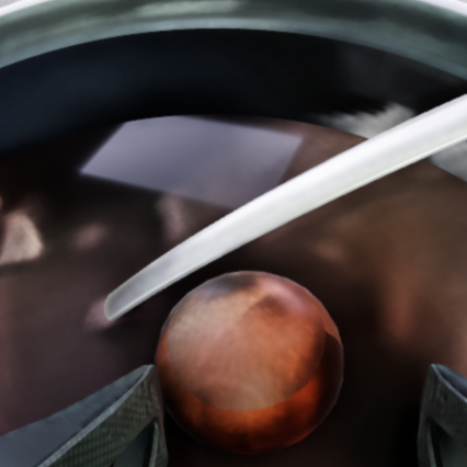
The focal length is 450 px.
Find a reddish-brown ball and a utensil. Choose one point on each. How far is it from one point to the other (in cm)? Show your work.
Reddish-brown ball: pixel (232, 382), depth ≈ 8.9 cm
Utensil: pixel (460, 124), depth ≈ 9.8 cm
Offset in the image plane ≈ 7.6 cm
Depth offset = 9.8 − 8.9 = 0.9 cm
Total distance = √(offset in the image plane² + depth offset²) = √(7.6² + 0.9²) = 7.7 cm
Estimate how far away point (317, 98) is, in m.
0.166
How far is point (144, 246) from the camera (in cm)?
13.7
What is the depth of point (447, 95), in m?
0.138
